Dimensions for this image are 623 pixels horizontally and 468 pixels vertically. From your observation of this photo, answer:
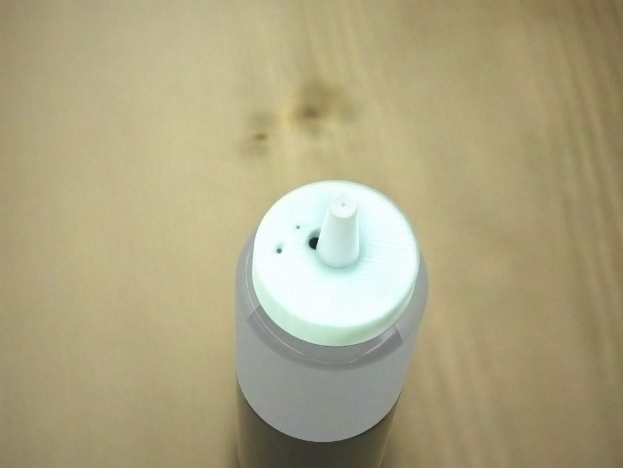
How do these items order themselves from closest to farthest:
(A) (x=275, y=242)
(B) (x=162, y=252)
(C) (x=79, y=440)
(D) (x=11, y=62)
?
1. (A) (x=275, y=242)
2. (C) (x=79, y=440)
3. (B) (x=162, y=252)
4. (D) (x=11, y=62)

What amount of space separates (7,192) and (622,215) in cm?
22.8

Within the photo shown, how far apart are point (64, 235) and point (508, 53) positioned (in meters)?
0.187

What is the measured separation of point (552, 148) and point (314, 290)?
225 mm

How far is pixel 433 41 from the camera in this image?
54.3 cm

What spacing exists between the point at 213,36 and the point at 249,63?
0.061 ft

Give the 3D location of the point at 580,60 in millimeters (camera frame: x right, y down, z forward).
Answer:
(106, -68, 542)

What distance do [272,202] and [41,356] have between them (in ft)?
0.330

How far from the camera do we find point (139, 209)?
0.503m

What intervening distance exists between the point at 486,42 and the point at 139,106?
0.139 metres

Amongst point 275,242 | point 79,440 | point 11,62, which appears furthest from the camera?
point 11,62

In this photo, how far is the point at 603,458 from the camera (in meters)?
0.468

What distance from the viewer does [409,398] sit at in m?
0.474

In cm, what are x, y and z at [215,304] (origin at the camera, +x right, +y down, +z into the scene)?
(-3.4, 2.5, 48.7)

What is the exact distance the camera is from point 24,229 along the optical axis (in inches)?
19.57

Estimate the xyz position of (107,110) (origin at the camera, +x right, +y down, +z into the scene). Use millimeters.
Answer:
(-77, -47, 522)

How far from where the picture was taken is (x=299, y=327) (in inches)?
12.73

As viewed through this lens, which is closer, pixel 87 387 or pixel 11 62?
pixel 87 387

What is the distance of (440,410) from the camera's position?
47.3 centimetres

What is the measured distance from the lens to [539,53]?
1.780 feet

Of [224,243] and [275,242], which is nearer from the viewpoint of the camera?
[275,242]

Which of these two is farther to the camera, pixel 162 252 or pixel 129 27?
pixel 129 27

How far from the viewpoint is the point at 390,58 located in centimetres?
53.8
